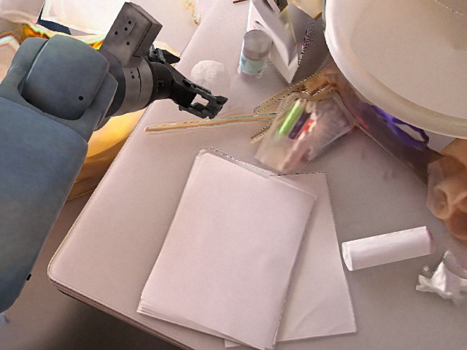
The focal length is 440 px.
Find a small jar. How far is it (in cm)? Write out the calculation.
Pixel: (252, 65)
Endpoints: (248, 75), (260, 29)
Apparent size = √((260 − 248)² + (75 − 29)²) = 48 px
True size ≈ 8.0 cm
Depth = focal length × true size / apparent size = 440 × 8.0 / 48 = 73.3 cm
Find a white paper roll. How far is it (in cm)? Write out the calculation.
Pixel: (373, 245)
Endpoints: (343, 257), (434, 239)
Apparent size = √((434 − 343)² + (257 − 239)²) = 93 px
True size ≈ 13.5 cm
Depth = focal length × true size / apparent size = 440 × 13.5 / 93 = 63.9 cm
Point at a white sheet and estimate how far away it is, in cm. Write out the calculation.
Pixel: (321, 284)
Endpoints: (304, 174), (314, 337)
Apparent size = √((314 − 304)² + (337 − 174)²) = 163 px
True size ≈ 24.3 cm
Depth = focal length × true size / apparent size = 440 × 24.3 / 163 = 65.6 cm
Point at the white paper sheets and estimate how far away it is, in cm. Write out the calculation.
Pixel: (218, 270)
Endpoints: (203, 331), (252, 172)
Apparent size = √((252 − 203)² + (331 − 172)²) = 166 px
True size ≈ 24.5 cm
Depth = focal length × true size / apparent size = 440 × 24.5 / 166 = 64.9 cm
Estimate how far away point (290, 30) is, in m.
0.72
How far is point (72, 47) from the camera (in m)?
0.42
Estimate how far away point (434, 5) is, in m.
0.79
